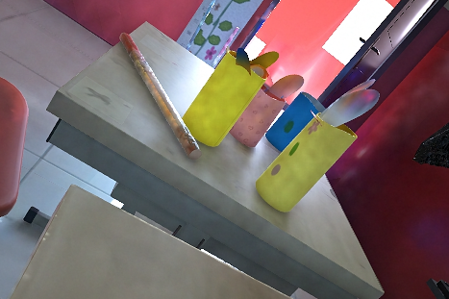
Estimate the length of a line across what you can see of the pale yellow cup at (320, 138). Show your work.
True span: about 21.2 cm
Edge pixels: (265, 201), (374, 79)
Apparent span = sqrt((374 - 265)^2 + (201 - 79)^2) = 164 px
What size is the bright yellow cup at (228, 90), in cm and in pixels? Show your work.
True span: about 13.3 cm
Edge pixels: (197, 140), (248, 59)
Apparent span = sqrt((248 - 197)^2 + (140 - 59)^2) = 96 px
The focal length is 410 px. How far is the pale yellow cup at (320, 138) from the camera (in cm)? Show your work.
Distance = focal length * true span / apparent span = 410 * 21.2 / 164 = 53.0 cm
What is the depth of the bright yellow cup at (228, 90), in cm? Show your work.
Distance = focal length * true span / apparent span = 410 * 13.3 / 96 = 56.8 cm
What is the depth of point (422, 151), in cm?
29.2
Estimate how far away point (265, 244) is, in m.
0.531
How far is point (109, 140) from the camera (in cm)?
46.9
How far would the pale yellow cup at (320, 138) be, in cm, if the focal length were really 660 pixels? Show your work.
Distance = focal length * true span / apparent span = 660 * 21.2 / 164 = 85.3 cm
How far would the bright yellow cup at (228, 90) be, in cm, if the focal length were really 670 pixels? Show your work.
Distance = focal length * true span / apparent span = 670 * 13.3 / 96 = 92.8 cm
